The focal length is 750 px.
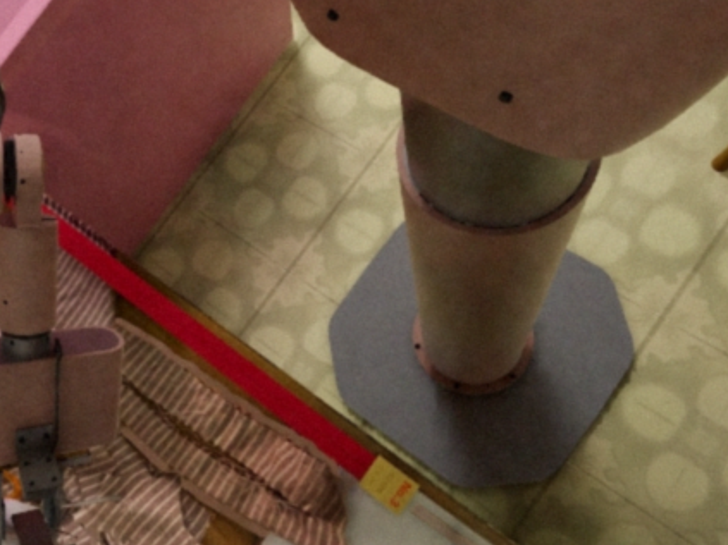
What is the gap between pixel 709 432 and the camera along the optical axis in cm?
141.6

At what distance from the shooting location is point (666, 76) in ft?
1.140

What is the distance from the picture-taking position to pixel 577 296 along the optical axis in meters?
1.484

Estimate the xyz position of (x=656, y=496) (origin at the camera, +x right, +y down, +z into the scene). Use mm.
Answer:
(462, 369, 1392)

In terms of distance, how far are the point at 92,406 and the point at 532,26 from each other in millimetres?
394

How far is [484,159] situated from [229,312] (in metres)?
1.054

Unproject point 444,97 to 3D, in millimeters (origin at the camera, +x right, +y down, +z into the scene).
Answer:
(43, -102, 453)

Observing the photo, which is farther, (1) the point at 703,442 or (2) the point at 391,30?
(1) the point at 703,442

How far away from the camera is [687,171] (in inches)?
61.29

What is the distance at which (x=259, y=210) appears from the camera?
1615mm

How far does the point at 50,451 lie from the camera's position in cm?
51.8

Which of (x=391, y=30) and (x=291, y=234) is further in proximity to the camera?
(x=291, y=234)

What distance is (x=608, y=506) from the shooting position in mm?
1392

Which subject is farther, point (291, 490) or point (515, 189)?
point (291, 490)

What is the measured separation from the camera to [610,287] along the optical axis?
58.43 inches

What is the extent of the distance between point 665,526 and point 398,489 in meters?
0.855

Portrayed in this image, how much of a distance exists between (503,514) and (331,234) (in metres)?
0.612

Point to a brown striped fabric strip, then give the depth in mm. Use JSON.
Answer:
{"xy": [167, 394], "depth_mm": 727}
